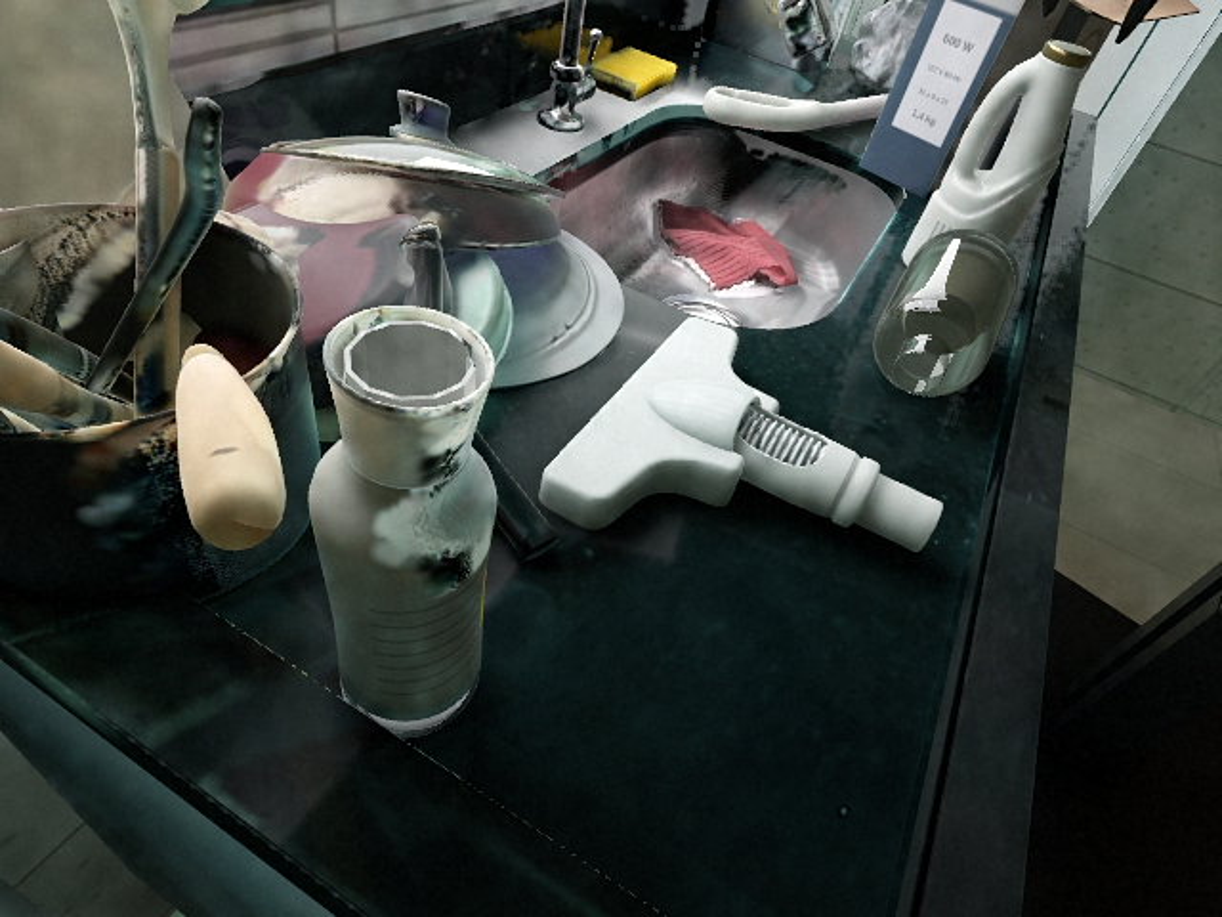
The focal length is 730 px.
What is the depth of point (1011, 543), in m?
0.41
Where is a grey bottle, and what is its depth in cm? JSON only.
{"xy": [421, 551], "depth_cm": 21.3}
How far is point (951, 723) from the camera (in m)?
0.33
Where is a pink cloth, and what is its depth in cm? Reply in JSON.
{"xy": [692, 235], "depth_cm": 92.4}
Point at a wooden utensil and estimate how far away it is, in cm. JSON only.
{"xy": [218, 449], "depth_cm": 12.3}
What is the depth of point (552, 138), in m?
0.74
